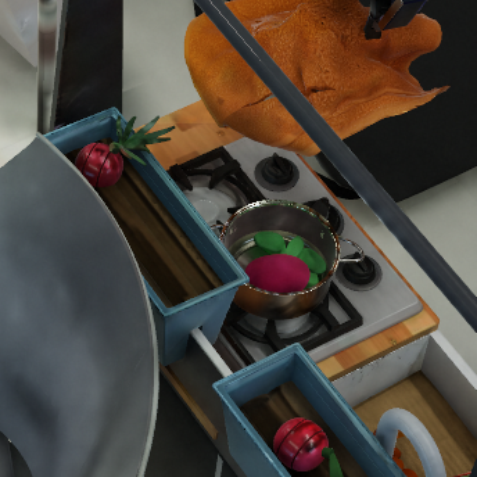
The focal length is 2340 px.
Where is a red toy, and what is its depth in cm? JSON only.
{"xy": [296, 437], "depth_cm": 223.5}
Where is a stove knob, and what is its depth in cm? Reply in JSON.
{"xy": [358, 276], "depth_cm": 252.8}
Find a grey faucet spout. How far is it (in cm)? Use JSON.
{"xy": [433, 465], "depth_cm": 216.7}
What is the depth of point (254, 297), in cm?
244.8
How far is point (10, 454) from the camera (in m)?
2.573
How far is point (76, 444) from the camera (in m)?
2.383
